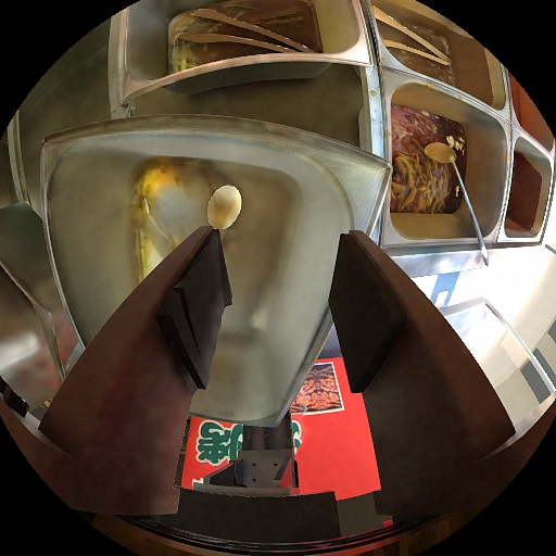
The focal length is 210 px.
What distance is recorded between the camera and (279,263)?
0.289 m

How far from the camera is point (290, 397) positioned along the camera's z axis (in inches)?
8.20

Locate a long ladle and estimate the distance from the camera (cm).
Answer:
[438,152], 26.3 cm

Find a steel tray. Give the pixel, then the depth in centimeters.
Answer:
(508,230), 30.6 centimeters

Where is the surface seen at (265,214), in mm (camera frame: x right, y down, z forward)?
(-16, -79, 259)

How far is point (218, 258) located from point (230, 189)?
8.06 inches

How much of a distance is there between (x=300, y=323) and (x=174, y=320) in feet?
0.576

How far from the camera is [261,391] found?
270mm

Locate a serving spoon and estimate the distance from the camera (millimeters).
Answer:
[223, 203], 246 millimeters

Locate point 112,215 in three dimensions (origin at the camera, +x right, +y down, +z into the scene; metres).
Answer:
(-0.194, -0.073, 0.190)

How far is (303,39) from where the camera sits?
0.204 m

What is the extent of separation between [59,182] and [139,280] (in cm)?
20.9

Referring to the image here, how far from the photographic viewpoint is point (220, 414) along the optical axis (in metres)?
0.240

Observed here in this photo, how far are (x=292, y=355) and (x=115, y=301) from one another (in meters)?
0.240

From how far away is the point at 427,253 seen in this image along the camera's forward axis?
29.4 centimetres

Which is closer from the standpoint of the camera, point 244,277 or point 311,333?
point 311,333

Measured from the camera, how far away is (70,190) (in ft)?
0.376

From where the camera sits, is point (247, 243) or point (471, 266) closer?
point (247, 243)

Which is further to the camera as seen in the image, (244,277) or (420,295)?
(244,277)

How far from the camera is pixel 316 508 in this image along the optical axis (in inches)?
6.31
